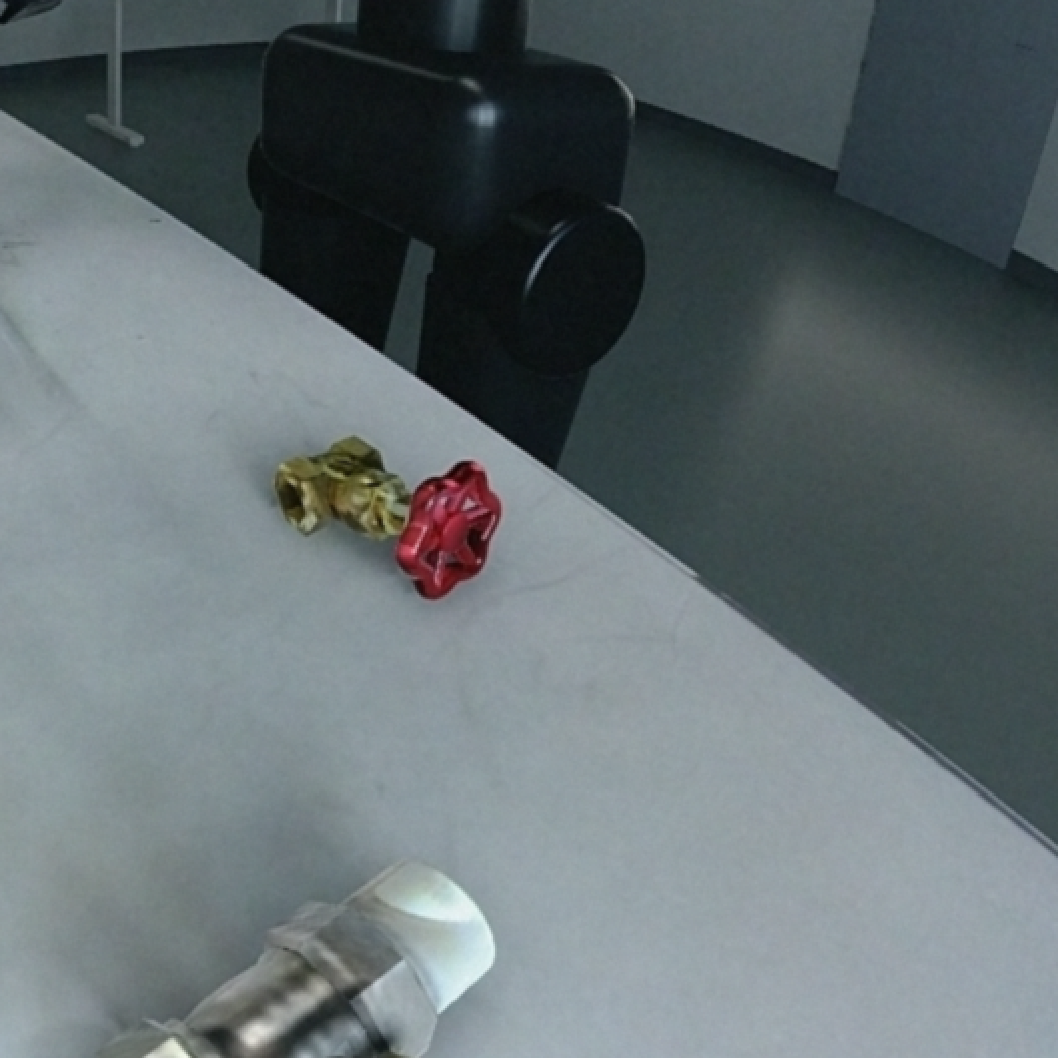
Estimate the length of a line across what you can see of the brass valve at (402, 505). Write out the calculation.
Physical size: about 7.3 cm
Opposite edges: (310, 457), (488, 550)
Size in pixels = sqrt((488 - 310)^2 + (550 - 457)^2) = 201 px
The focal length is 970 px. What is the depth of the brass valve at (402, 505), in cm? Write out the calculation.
Distance = focal length * physical size / size in pixels = 970 * 7.3 / 201 = 35.2 cm
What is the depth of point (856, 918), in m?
0.231
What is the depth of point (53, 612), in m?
0.298
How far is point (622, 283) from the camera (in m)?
0.625
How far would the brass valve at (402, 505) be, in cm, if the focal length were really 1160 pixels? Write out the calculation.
Distance = focal length * physical size / size in pixels = 1160 * 7.3 / 201 = 42.1 cm
